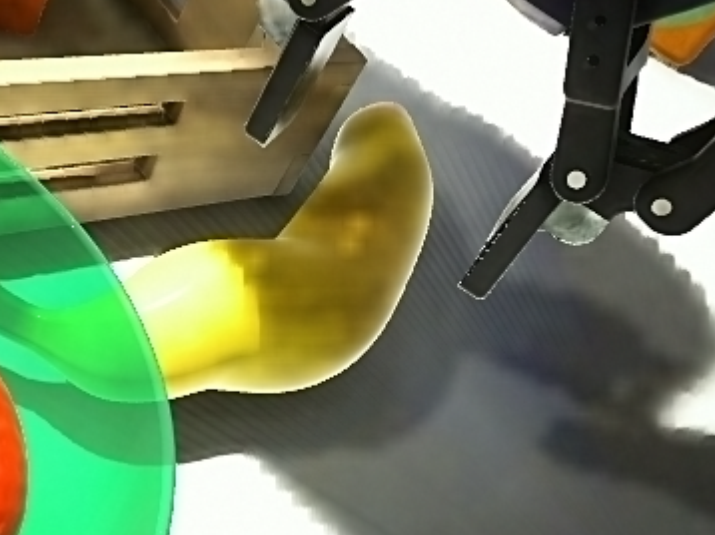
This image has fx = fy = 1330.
Q1. Tell me if the point at 366,334 is farther away than the point at 384,44.
A) Yes B) No
A1. B

Q2. the depth at the point at 82,182?
A) 345 mm B) 740 mm C) 161 mm
A2. A

Q3. What's the as-the-crow-flies distance from the point at 664,348 to the yellow banana at 290,342?
A) 177 mm B) 320 mm C) 579 mm D) 98 mm
A3. A

Q4. What distance is the yellow banana at 290,342 from the camera at?
A) 313 mm B) 673 mm C) 1449 mm
A4. A

Q5. Order the point at 232,482 and the point at 664,348 by distance to the camera: which is closest?
A) the point at 232,482 B) the point at 664,348
A5. A

Q6. How far from the camera would you say the point at 356,336 is?
A) 570 mm B) 329 mm
A6. B

Q7. What's the distance from my viewpoint to the point at 536,190?
A) 1333 mm B) 638 mm C) 147 mm D) 306 mm
A7. D

